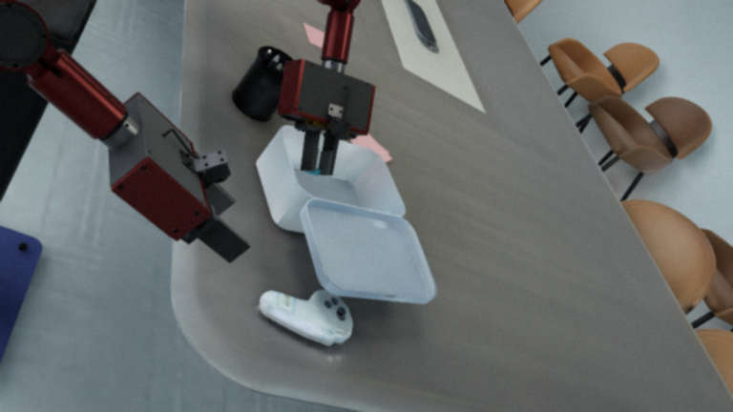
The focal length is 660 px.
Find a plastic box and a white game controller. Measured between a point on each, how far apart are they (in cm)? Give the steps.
Plastic box: pixel (343, 234), depth ≈ 97.2 cm
White game controller: pixel (325, 315), depth ≈ 88.6 cm
Offset in the image plane ≈ 10.7 cm
Depth offset = 97.2 − 88.6 = 8.6 cm
Total distance = √(offset in the image plane² + depth offset²) = √(10.7² + 8.6²) = 13.7 cm
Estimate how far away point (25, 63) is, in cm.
55.5
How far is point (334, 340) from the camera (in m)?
0.881
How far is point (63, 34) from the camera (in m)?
0.934
